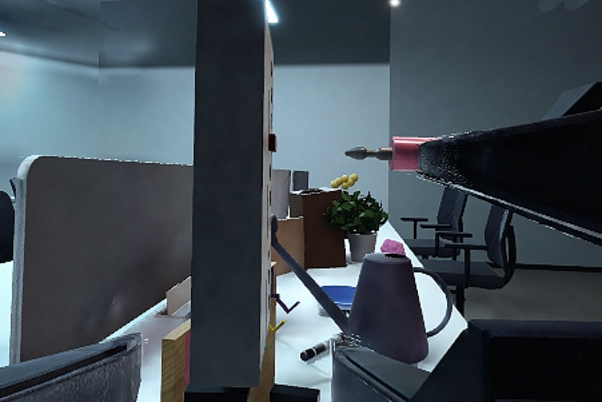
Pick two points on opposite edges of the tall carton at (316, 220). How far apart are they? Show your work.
Real size ≈ 27.0 cm
Edges: (314, 188), (320, 268)
Apparent size = sqrt((320 - 314)^2 + (268 - 188)^2) = 80 px
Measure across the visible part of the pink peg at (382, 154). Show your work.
Real size ≈ 2.3 cm
Edges: (346, 154), (413, 154)
Apparent size = 413 - 346 = 67 px
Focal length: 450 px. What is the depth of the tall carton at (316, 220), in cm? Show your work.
Distance = focal length * real size / apparent size = 450 * 27.0 / 80 = 151.9 cm
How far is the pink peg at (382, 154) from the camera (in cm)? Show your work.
Distance = focal length * real size / apparent size = 450 * 2.3 / 67 = 15.4 cm
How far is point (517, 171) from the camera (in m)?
0.146
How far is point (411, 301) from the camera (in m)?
0.785
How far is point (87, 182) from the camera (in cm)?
74.1
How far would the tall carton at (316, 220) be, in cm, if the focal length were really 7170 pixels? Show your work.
Distance = focal length * real size / apparent size = 7170 * 27.0 / 80 = 2419.9 cm
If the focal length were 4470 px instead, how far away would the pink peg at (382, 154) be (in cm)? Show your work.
Distance = focal length * real size / apparent size = 4470 * 2.3 / 67 = 153.4 cm
